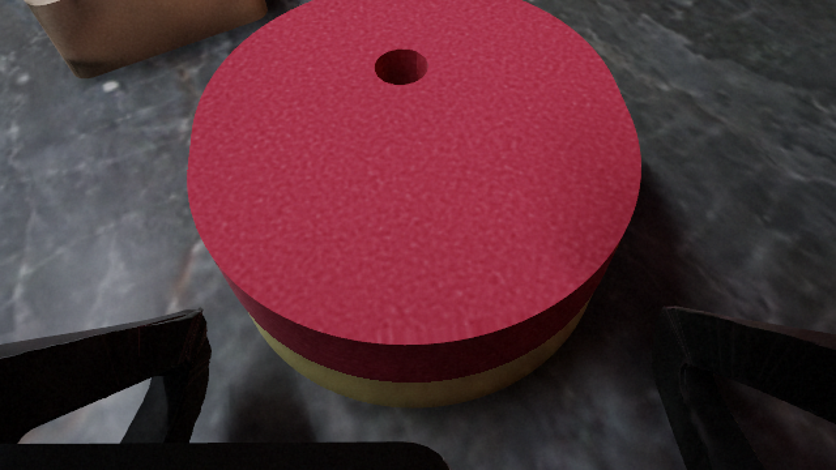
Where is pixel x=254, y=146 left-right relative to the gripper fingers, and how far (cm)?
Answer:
3.8 cm left
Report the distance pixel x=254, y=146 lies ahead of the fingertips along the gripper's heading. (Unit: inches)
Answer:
0.7 in
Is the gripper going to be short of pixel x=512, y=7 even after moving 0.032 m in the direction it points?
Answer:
Yes
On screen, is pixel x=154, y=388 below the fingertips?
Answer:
Yes
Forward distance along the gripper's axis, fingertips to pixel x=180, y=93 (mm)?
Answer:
85 mm
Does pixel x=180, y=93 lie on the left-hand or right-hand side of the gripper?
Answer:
Left
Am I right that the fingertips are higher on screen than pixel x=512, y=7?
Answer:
No
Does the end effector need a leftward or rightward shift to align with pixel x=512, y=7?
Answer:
Right
